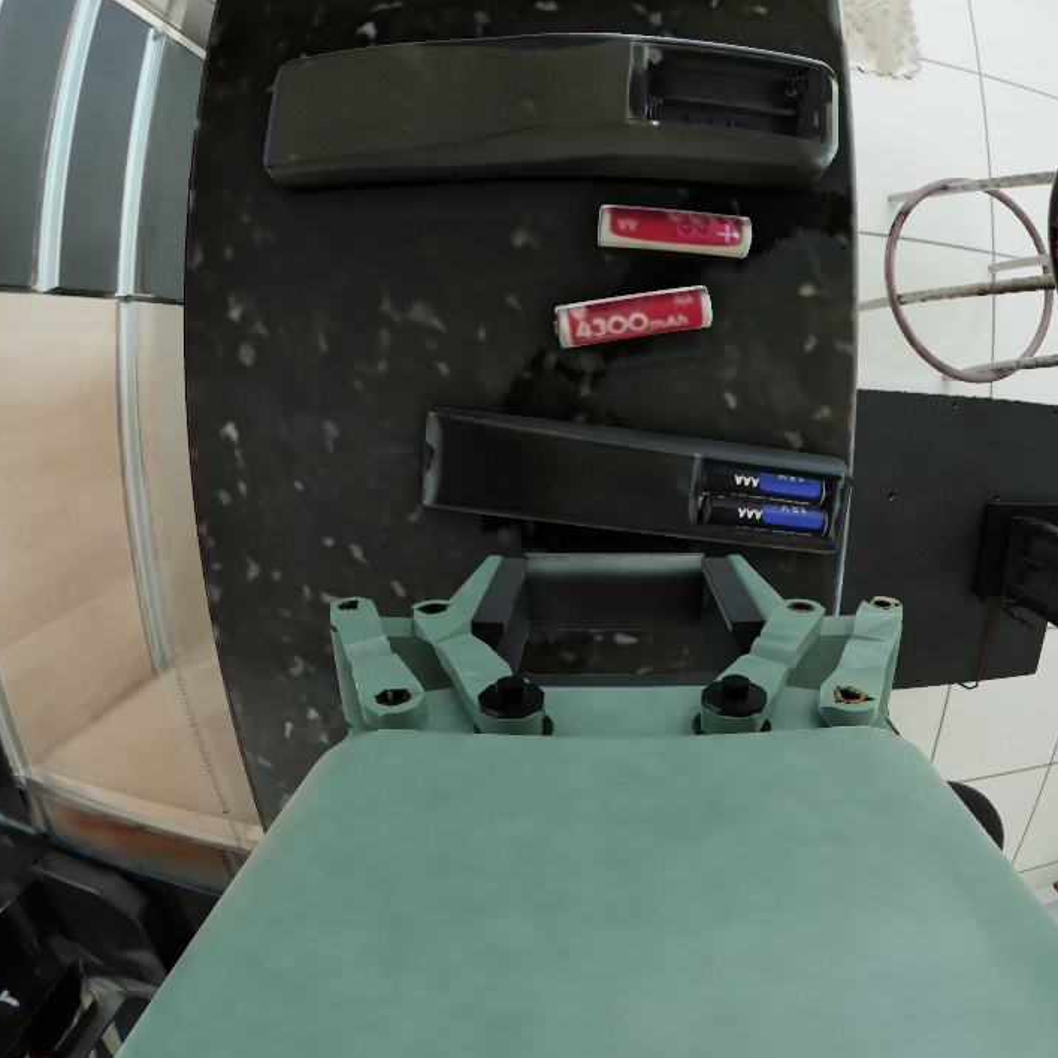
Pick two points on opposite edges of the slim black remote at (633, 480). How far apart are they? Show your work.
True size ≈ 14.9 cm
Endpoints: (424, 456), (847, 505)
Apparent size = √((847 - 424)² + (505 - 456)²) = 426 px
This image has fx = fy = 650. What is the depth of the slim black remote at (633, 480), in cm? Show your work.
Depth = focal length · true size / apparent size = 650 · 14.9 / 426 = 22.7 cm
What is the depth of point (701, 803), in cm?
6.7
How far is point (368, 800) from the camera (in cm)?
6.6
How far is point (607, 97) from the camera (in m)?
0.17
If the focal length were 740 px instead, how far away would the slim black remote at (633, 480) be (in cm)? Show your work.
Depth = focal length · true size / apparent size = 740 · 14.9 / 426 = 25.9 cm
